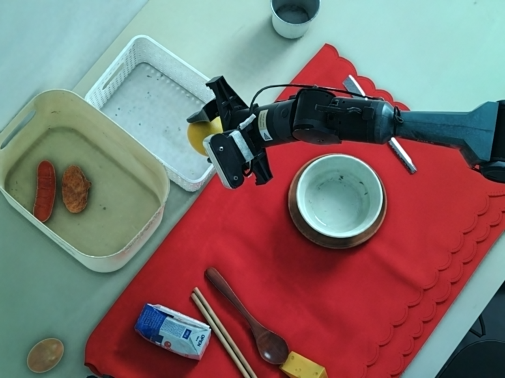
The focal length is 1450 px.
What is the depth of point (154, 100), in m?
2.24
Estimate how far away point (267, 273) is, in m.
2.17
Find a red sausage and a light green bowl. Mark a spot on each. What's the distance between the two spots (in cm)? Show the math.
Red sausage: at (48, 181), depth ≈ 216.7 cm
Light green bowl: at (354, 193), depth ≈ 220.4 cm
Difference across the image ≈ 45.9 cm
Depth difference = 220.4 − 216.7 = 3.7 cm
Straight-line distance = √(difference across the image² + depth difference²) = √(45.9² + 3.7²) = 46.0 cm
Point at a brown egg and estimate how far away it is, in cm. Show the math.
Location: (40, 354)
Opposite edges: (30, 369), (59, 340)
Size in the image = √((59 − 30)² + (369 − 340)²) = 41 px
Real size ≈ 5.9 cm
Distance from the camera = focal length × real size / size in the image = 1450 × 5.9 / 41 = 208.7 cm
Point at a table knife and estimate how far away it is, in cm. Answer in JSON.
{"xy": [396, 149], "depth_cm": 223.5}
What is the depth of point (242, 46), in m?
2.28
